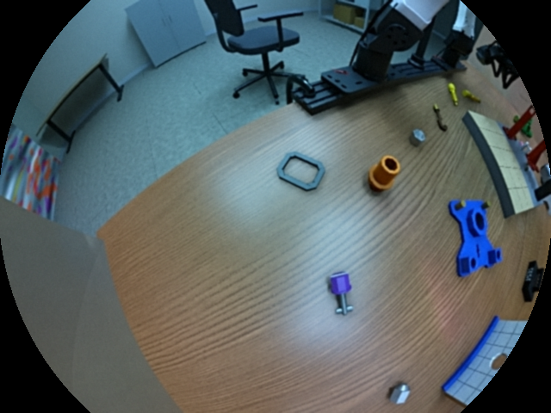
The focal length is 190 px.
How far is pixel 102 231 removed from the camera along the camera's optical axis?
0.252 metres

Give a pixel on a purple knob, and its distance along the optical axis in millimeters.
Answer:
(337, 281), 176 millimeters

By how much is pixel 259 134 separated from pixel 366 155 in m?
0.164

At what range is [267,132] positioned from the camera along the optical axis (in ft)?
0.920

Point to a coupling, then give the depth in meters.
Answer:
(380,175), 0.198 meters

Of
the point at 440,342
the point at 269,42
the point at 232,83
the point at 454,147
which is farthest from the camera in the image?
the point at 232,83

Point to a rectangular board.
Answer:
(469, 120)

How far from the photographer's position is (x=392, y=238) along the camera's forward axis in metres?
0.207

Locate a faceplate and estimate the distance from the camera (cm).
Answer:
(470, 250), 17.3 cm

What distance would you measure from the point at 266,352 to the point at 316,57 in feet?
7.532

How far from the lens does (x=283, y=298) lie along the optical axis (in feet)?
0.647

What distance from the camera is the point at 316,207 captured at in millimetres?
231

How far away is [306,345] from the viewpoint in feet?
0.572

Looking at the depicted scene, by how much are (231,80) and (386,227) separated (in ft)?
6.156

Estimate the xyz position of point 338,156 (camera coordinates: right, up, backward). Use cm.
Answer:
(9.0, 7.1, -25.4)

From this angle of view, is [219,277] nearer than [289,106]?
Yes

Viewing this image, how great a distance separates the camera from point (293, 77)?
0.272 metres

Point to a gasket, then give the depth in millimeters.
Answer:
(318, 175), 239 millimeters

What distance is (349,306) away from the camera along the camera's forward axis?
0.587 feet

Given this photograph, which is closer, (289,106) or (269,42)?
(289,106)

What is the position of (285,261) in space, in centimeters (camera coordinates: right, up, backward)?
(1.1, -6.3, -21.2)

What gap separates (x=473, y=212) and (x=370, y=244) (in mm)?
190
